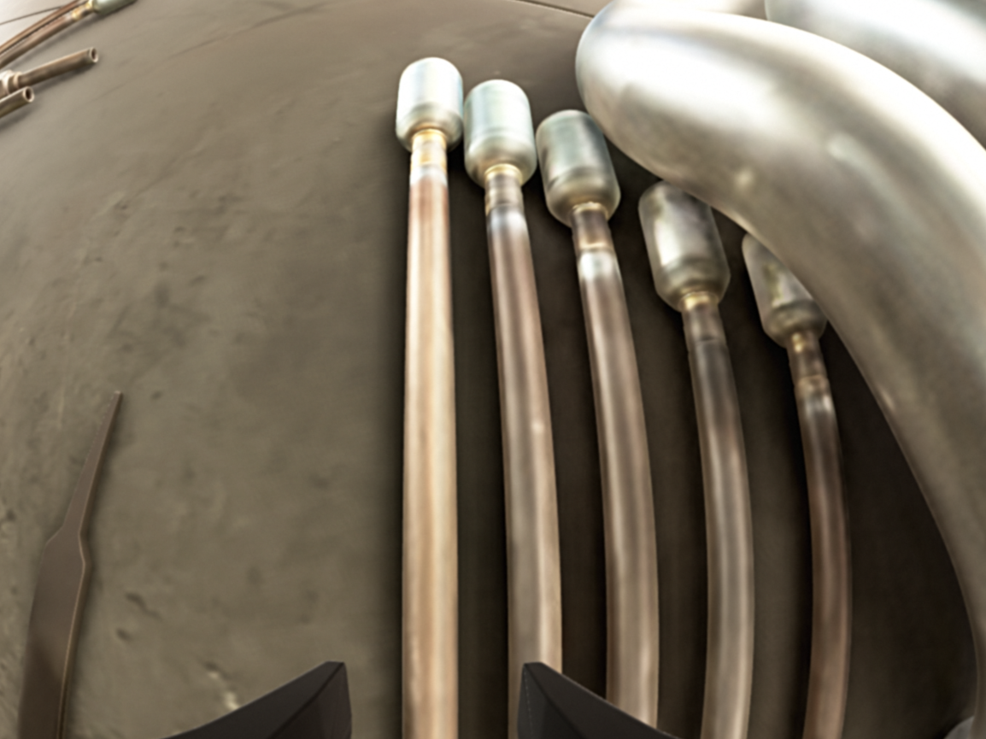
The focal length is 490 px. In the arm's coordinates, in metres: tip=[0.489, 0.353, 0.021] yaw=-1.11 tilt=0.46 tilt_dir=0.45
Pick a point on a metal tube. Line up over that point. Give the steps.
Metal tube: pixel (432, 677)
Going straight down, the gripper lands at: (435, 656)
Offset right in the image: about 0.000 m
Offset up in the image: about -0.005 m
Image right, in the arm's axes = (cos(yaw), sin(yaw)) = (cos(-1.11), sin(-1.11)) = (0.445, -0.896)
Image up, in the arm's axes = (-sin(yaw), cos(yaw)) = (0.896, 0.445)
Move = offset right * image right + offset up * image up = 0.000 * (0.445, -0.896) + (-0.005) * (0.896, 0.445) = (-0.004, -0.002) m
Target = tip + move = (0.489, 0.353) + (-0.004, -0.002) = (0.485, 0.351) m
Distance to move = sqrt((-0.004)^2 + (-0.002)^2) = 0.004 m
Lined up already (within 0.02 m)? 0.004 < 0.02, so yes
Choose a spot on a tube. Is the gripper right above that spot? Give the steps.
Tube: pixel (522, 412)
Going straight down, the gripper lands at: (435, 656)
Offset right in the image: about 0.022 m
Offset up in the image: about 0.060 m
Image right, in the arm's axes = (cos(yaw), sin(yaw)) = (cos(-1.11), sin(-1.11)) = (0.445, -0.896)
Image up, in the arm's axes = (-sin(yaw), cos(yaw)) = (0.896, 0.445)
Move = offset right * image right + offset up * image up = 0.022 * (0.445, -0.896) + 0.060 * (0.896, 0.445) = (0.064, 0.007) m
Target = tip + move = (0.489, 0.353) + (0.064, 0.007) = (0.553, 0.360) m
Distance to move = sqrt(0.064^2 + 0.007^2) = 0.064 m
Lined up (within 0.02 m)? 0.064 >= 0.02, so no
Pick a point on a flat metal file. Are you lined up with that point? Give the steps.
Flat metal file: pixel (45, 696)
Going straight down, the gripper lands at: (435, 656)
Offset right in the image: about -0.126 m
Offset up in the image: about -0.040 m
Image right, in the arm's axes = (cos(yaw), sin(yaw)) = (cos(-1.11), sin(-1.11)) = (0.445, -0.896)
Image up, in the arm's axes = (-sin(yaw), cos(yaw)) = (0.896, 0.445)
Move = offset right * image right + offset up * image up = -0.126 * (0.445, -0.896) + (-0.040) * (0.896, 0.445) = (-0.092, 0.095) m
Target = tip + move = (0.489, 0.353) + (-0.092, 0.095) = (0.397, 0.448) m
Distance to move = sqrt((-0.092)^2 + 0.095^2) = 0.132 m
Lined up (within 0.02 m)? 0.132 >= 0.02, so no
